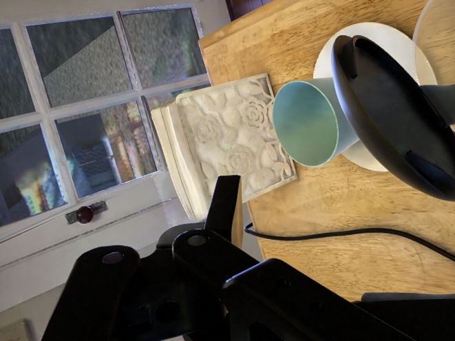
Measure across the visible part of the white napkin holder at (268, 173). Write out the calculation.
Actual size ≈ 15.7 cm
Edge pixels: (214, 85), (247, 201)
Apparent size = √((247 − 214)² + (201 − 85)²) = 121 px
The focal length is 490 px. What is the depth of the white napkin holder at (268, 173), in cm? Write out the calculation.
Depth = focal length × actual size / apparent size = 490 × 15.7 / 121 = 63.6 cm
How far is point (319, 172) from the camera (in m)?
0.68
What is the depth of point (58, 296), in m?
1.55
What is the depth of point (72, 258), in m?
1.58
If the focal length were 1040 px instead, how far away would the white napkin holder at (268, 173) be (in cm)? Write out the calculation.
Depth = focal length × actual size / apparent size = 1040 × 15.7 / 121 = 134.9 cm
